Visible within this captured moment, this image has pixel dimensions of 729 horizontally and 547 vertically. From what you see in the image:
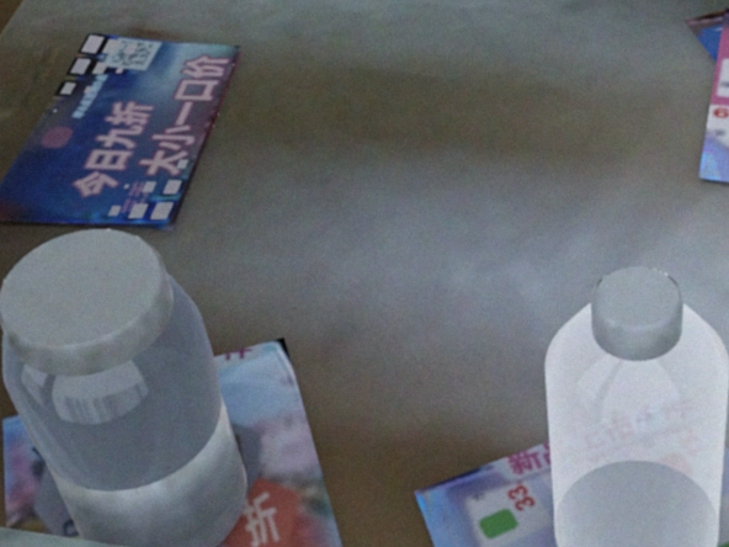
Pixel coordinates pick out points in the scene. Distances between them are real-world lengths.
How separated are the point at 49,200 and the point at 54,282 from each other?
9.15 inches

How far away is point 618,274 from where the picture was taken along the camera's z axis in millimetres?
446

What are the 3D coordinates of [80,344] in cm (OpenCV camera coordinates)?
(-9.3, 2.3, 48.8)

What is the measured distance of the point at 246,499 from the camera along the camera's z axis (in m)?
0.591

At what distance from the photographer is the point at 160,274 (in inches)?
19.93

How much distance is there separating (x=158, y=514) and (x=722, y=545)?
211 mm

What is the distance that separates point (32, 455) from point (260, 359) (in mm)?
103

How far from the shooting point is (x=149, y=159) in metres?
0.746

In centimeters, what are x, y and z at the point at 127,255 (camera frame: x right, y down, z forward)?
(-8.2, -0.6, 51.5)

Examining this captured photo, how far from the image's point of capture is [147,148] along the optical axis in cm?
75.2

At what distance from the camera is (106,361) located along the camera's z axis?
0.494m

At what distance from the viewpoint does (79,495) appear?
1.779 ft

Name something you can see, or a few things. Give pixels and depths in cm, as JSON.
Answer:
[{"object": "jar", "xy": [177, 449], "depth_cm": 52.7}, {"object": "translucent white bottle", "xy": [616, 453], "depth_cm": 44.9}]

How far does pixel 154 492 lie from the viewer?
53.7cm

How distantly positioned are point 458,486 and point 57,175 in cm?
28.6
